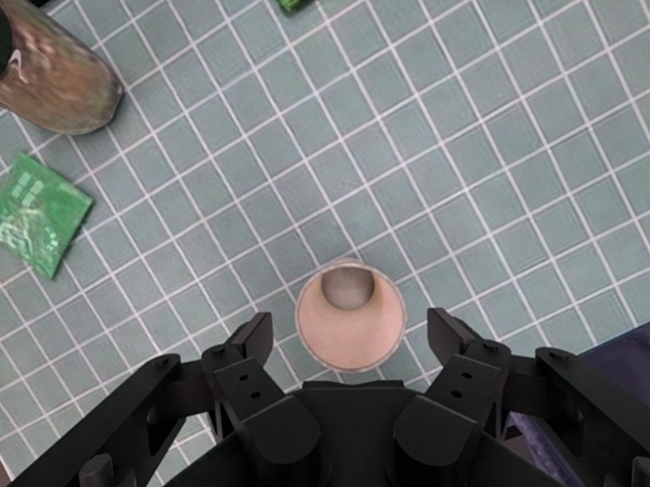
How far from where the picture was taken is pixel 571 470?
0.310 metres

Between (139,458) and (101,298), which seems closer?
(139,458)

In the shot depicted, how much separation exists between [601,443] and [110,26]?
404 millimetres

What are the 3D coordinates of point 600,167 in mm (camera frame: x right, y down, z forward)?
(243, -67, 212)

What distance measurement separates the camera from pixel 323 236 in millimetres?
236

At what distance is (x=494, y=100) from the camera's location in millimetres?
212

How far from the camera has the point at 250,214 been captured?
0.239 meters

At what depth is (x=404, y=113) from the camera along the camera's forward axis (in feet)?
0.719

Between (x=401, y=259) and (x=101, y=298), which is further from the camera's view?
(x=101, y=298)

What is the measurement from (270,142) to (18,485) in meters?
0.229

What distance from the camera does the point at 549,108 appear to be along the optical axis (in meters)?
0.210

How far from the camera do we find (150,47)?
0.752 feet

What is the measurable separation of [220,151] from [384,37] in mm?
180

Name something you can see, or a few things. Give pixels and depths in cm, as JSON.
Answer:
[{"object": "paper cup", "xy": [364, 301], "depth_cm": 23.6}, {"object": "green packet", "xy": [37, 193], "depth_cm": 24.7}, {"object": "jar", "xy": [46, 60], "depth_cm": 17.9}]

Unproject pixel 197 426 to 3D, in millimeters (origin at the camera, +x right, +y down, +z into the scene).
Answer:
(-133, 191, 268)

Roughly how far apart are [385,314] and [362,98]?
0.188m

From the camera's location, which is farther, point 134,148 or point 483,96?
point 134,148

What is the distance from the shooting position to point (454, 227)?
0.227 metres
